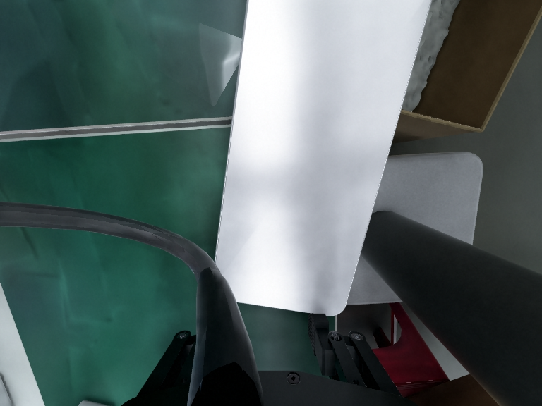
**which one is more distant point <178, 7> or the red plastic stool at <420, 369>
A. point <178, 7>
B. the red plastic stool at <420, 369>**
B. the red plastic stool at <420, 369>

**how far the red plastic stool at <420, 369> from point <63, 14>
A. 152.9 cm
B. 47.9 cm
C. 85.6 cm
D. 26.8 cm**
C. 85.6 cm

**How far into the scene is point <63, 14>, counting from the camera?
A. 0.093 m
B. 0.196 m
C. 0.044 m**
A. 0.093 m

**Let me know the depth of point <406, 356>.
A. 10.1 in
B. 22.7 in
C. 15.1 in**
B. 22.7 in

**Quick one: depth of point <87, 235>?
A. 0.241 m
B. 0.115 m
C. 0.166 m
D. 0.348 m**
B. 0.115 m

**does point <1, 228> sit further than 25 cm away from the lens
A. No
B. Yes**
A. No

